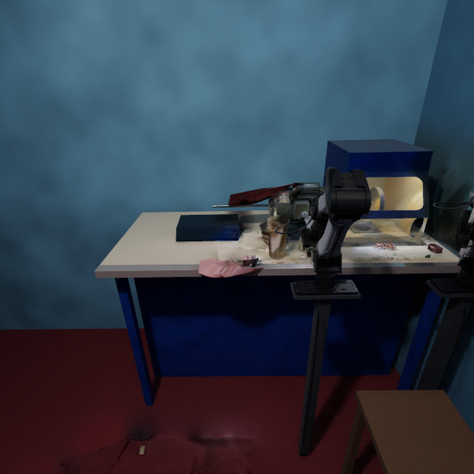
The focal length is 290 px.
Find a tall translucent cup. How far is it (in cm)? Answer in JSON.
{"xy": [278, 240], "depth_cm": 112.8}
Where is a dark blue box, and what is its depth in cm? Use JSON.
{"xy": [213, 224], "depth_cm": 135.1}
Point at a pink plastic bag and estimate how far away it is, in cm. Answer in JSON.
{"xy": [207, 269], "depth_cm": 109.0}
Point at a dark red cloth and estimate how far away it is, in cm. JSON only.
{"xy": [245, 198], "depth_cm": 132.9}
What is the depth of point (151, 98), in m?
1.46
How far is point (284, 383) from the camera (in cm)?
169.9
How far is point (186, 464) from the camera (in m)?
1.34
